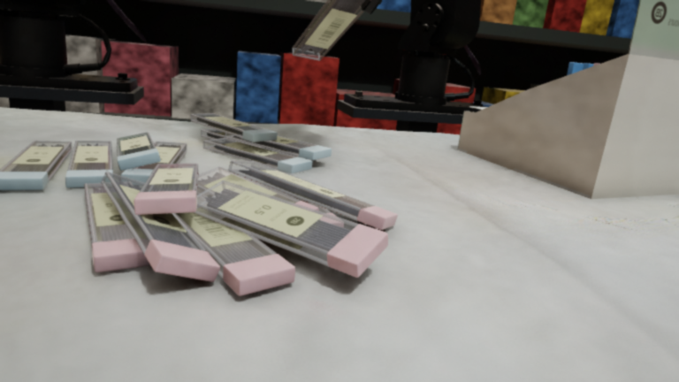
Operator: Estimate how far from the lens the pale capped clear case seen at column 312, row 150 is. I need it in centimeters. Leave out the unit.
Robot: 26.9
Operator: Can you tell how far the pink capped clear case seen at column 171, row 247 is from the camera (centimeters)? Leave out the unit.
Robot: 13.1
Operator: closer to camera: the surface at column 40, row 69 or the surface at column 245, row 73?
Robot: surface at column 40, row 69
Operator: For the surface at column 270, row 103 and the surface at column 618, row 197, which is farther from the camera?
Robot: surface at column 270, row 103
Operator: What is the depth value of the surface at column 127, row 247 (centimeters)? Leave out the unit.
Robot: 14.0
